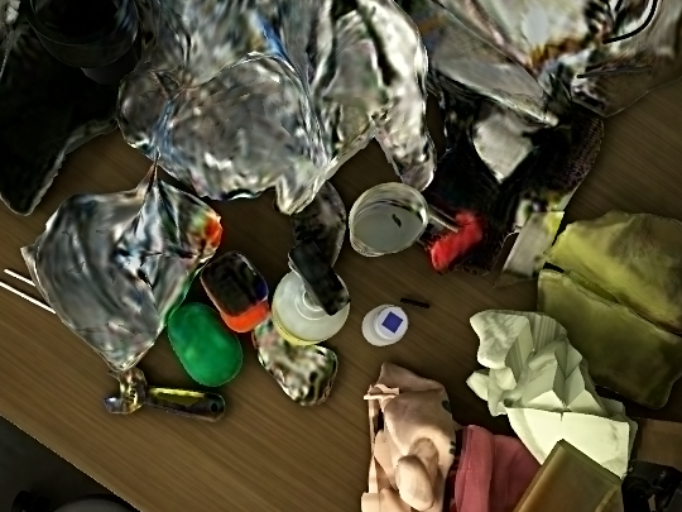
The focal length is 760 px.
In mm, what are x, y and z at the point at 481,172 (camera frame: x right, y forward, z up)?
(150, 803, 89)

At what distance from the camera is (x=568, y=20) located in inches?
33.02

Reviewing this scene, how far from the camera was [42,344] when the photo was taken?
0.746 metres

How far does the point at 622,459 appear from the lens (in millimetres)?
655

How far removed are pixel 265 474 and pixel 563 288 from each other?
1.171ft

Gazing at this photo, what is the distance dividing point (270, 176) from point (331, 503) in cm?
33.2

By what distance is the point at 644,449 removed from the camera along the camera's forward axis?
65.7 centimetres

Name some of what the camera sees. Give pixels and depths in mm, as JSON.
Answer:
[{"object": "plastic bags", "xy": [244, 37], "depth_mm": 655}, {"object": "pale crumpled shirt", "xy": [520, 352], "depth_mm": 695}, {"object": "yellow-green cloth", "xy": [629, 365], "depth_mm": 783}, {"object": "crumpled plastic bag", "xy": [359, 41], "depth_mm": 739}]

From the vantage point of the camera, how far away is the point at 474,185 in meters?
0.801

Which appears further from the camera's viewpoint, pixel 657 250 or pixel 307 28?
pixel 657 250

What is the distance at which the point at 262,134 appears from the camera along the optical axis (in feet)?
2.327

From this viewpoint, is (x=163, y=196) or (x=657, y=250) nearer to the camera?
(x=163, y=196)

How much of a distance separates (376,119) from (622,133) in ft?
0.961

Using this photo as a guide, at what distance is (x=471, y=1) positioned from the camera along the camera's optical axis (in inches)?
31.25

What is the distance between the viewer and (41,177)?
73.4 centimetres

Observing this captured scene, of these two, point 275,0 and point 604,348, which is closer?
point 275,0

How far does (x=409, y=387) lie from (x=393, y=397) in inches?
1.04

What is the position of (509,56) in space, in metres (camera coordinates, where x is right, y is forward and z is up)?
(0.175, 0.783, 0.207)
